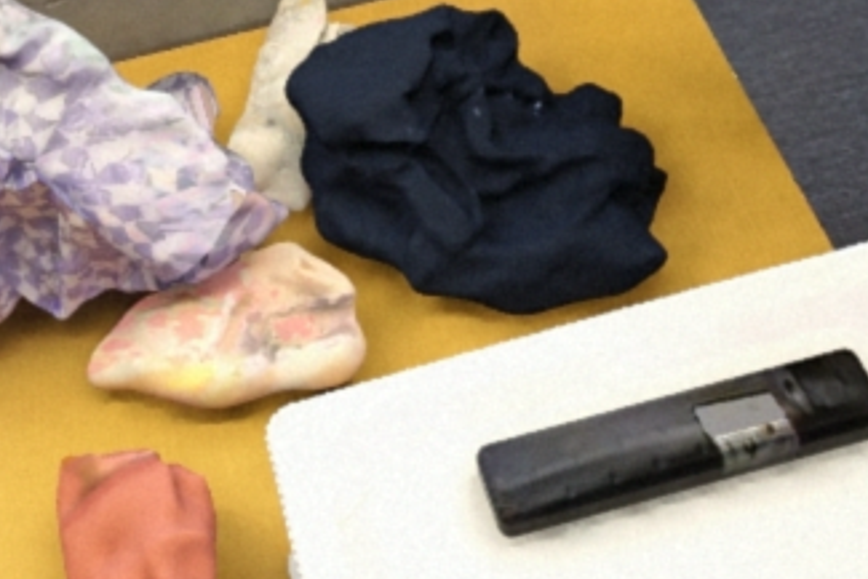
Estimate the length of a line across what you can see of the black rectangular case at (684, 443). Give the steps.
Actual span: about 4.6 cm
Edge pixels: (671, 395), (696, 487)
Apparent span = sqrt((696 - 671)^2 + (487 - 395)^2) = 95 px
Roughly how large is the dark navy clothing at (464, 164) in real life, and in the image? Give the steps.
Actual span: about 21.5 cm
Edge pixels: (312, 199), (627, 127)
Apparent span = sqrt((627 - 312)^2 + (199 - 127)^2) = 323 px
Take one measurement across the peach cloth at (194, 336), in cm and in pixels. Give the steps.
Actual span: about 18.0 cm
Edge pixels: (91, 356), (355, 305)
Apparent span = sqrt((355 - 91)^2 + (356 - 305)^2) = 269 px
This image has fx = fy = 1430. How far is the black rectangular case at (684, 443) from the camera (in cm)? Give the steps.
Distance from the camera = focal length * actual span / apparent span = 1430 * 4.6 / 95 = 69.2 cm
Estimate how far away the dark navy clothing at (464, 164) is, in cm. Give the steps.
Distance from the camera = focal length * actual span / apparent span = 1430 * 21.5 / 323 = 95.2 cm
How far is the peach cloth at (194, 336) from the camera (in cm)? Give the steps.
Distance from the camera = focal length * actual span / apparent span = 1430 * 18.0 / 269 = 95.7 cm
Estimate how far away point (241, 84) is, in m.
1.118
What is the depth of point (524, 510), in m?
0.678
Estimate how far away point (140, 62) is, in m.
1.143
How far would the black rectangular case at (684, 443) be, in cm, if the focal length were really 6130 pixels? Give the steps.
Distance from the camera = focal length * actual span / apparent span = 6130 * 4.6 / 95 = 296.8 cm
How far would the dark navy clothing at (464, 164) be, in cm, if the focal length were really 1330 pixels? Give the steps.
Distance from the camera = focal length * actual span / apparent span = 1330 * 21.5 / 323 = 88.5 cm
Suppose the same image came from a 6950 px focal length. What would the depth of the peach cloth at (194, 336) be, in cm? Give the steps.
Distance from the camera = focal length * actual span / apparent span = 6950 * 18.0 / 269 = 465.1 cm
